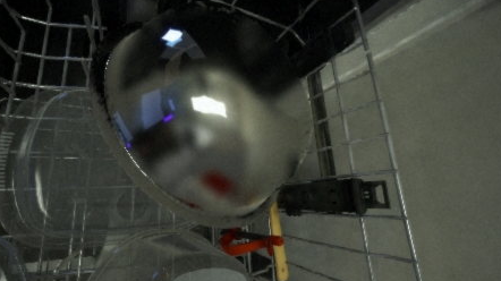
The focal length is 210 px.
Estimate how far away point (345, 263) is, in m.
0.40
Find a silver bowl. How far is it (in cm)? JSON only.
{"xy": [229, 161], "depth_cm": 16.9}
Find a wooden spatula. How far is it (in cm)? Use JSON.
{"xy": [280, 256], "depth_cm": 34.4}
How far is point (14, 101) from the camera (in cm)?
50.4
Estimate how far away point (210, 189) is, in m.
0.18
